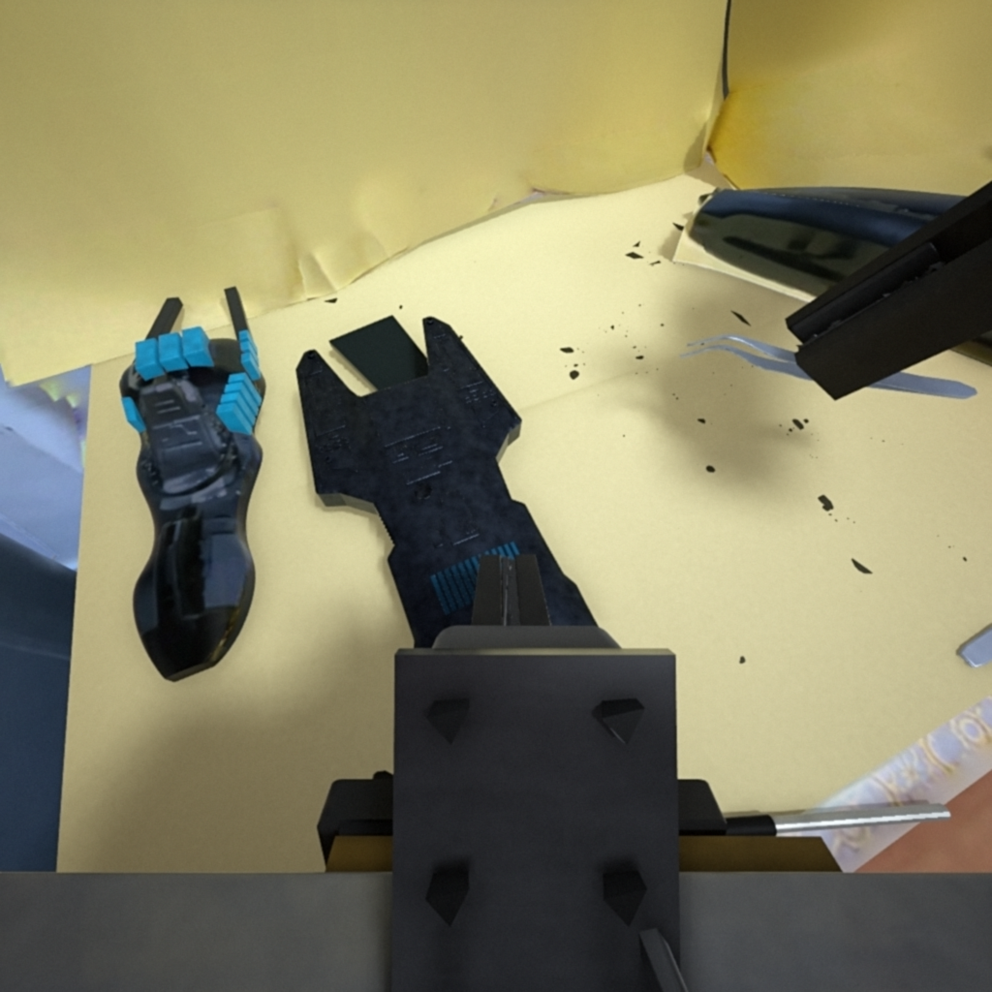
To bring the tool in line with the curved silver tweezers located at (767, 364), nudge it right.
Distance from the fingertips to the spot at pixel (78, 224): 0.364 meters.
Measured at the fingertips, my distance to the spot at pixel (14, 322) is 0.366 meters.
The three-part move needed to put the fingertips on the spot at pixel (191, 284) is 0.215 meters to the left, 0.104 meters up and 0.219 meters forward.
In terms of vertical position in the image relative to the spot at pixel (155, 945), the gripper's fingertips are further up.
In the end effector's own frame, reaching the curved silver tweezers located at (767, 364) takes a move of 0.116 meters to the right, 0.065 meters up and 0.080 meters forward.
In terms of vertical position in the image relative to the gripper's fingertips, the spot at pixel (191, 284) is further up.
